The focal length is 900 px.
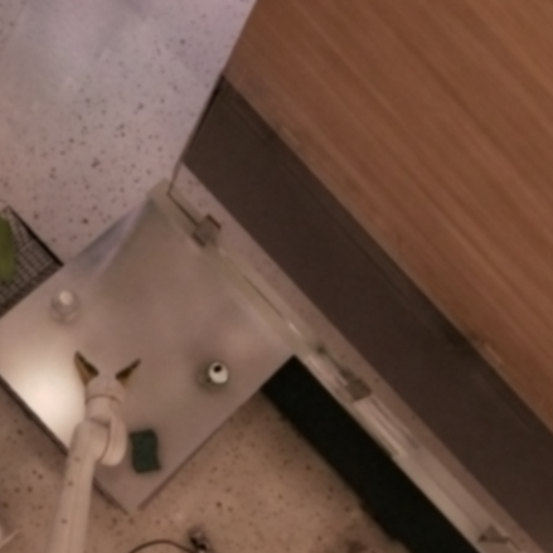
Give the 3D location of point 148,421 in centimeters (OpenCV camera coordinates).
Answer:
(-33.8, 38.0, 234.7)

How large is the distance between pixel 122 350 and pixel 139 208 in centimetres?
39.5

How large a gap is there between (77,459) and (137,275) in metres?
0.609

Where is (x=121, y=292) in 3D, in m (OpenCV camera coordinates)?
(-0.415, 0.044, 2.398)

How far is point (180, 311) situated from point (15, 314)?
1.415ft

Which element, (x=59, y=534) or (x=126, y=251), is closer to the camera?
(x=59, y=534)

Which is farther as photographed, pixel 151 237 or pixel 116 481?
pixel 151 237

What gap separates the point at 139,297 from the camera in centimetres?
240.8

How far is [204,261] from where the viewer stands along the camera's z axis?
97.47 inches

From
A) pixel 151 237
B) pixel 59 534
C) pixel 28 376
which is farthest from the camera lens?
pixel 151 237

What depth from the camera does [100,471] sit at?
2.289 metres

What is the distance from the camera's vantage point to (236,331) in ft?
8.064

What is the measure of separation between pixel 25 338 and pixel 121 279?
29.4cm

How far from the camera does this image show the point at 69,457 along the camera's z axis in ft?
6.476

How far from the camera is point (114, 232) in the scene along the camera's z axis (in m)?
2.426

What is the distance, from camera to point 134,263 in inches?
95.40

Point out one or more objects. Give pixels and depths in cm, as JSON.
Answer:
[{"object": "green can", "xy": [218, 370], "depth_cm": 241.0}]

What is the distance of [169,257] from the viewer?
2452 mm
